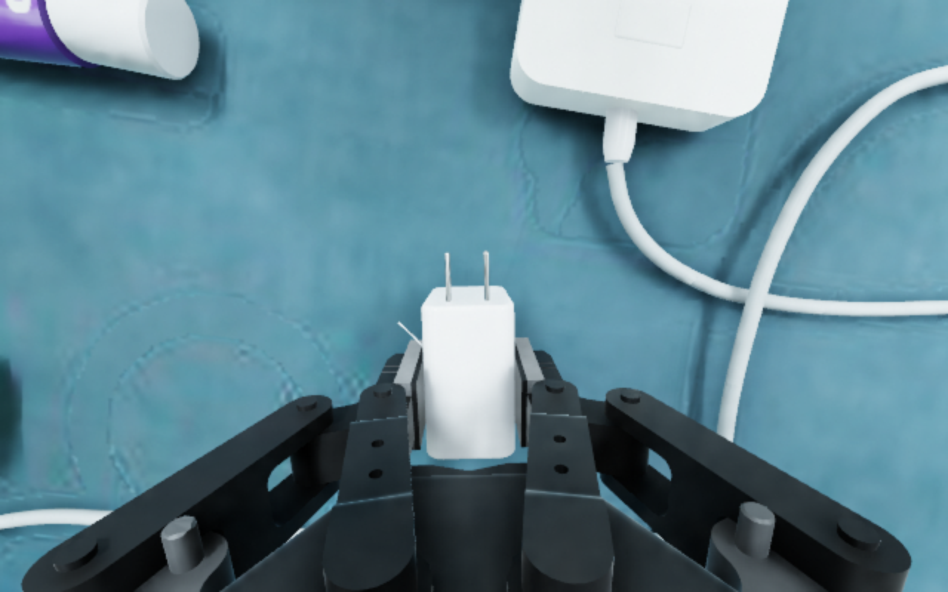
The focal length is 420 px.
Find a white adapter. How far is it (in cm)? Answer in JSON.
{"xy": [480, 426], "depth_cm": 13.4}
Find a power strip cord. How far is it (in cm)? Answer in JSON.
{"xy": [646, 247], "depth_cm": 17.6}
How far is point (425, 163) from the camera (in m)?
0.183
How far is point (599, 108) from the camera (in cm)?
16.8
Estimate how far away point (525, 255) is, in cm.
19.0
